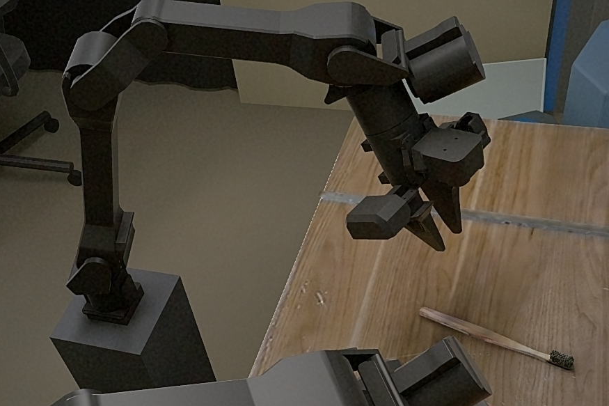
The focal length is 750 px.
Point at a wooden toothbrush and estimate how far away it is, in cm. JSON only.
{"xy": [472, 331], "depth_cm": 91.6}
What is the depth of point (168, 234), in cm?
240.1
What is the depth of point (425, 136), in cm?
75.5
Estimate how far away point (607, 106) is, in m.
1.95
